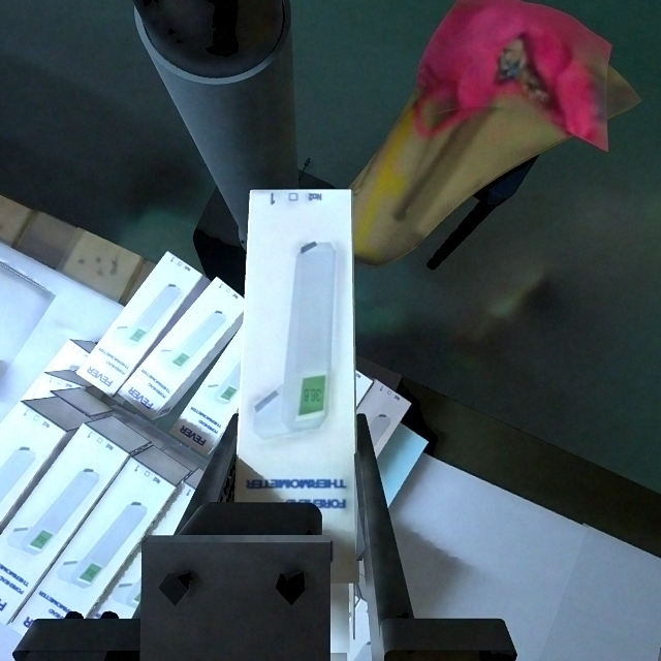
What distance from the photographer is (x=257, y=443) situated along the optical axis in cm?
14.3

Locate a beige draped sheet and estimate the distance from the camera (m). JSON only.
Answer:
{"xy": [452, 142], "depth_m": 0.748}

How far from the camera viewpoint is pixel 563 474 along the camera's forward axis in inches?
19.95

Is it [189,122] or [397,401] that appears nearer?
[397,401]

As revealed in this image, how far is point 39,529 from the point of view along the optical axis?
297mm

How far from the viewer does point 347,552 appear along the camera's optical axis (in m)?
0.134

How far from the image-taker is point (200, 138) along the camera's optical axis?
1.851 feet

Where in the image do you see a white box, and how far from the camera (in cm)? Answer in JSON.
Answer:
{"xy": [85, 399], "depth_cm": 36.8}

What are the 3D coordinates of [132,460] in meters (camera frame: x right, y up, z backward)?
(-0.160, -0.105, -0.308)

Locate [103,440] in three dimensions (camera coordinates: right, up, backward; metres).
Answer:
(-0.182, -0.088, -0.304)

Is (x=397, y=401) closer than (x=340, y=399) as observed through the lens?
No

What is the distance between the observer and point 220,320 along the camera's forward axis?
0.396 metres

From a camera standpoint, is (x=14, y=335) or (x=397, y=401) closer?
(x=397, y=401)

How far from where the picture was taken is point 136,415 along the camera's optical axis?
425mm

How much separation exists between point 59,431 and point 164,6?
0.385 m

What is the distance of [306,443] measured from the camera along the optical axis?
14.3 centimetres

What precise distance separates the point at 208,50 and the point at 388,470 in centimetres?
49.3

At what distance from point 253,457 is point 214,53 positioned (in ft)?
1.428

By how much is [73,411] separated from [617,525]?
0.659 m
